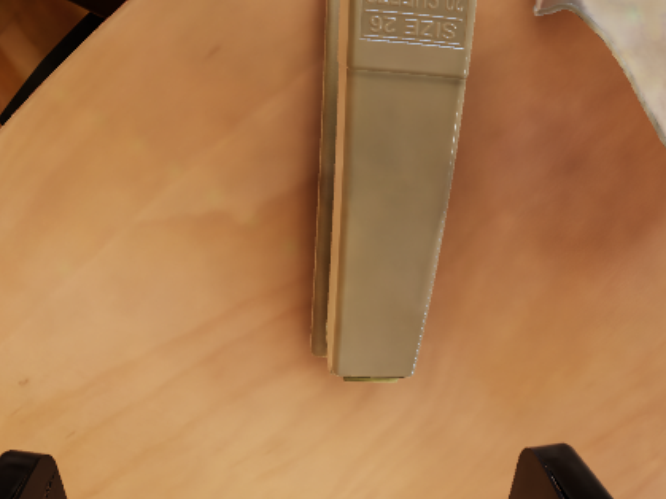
(1) Determine whether the stapler at (394, 16) or pixel (428, 228) is closer to the camera.
Solution: The stapler at (394, 16).
(2) Find out if pixel (8, 297) is farther than 0.09 meters from the camera
Reply YES or NO.
Solution: YES
(3) How much is the distance from the stapler at (394, 16) to pixel (69, 472)?
Solution: Around 0.224 meters, point to point.
(4) Would you say pixel (468, 313) is behind pixel (61, 127), depth-wise, from the camera's view? Reply YES or NO.
Solution: YES
(5) What's the 3D distance pixel (61, 127) to pixel (468, 313)?
Solution: Estimated: 0.166 meters.
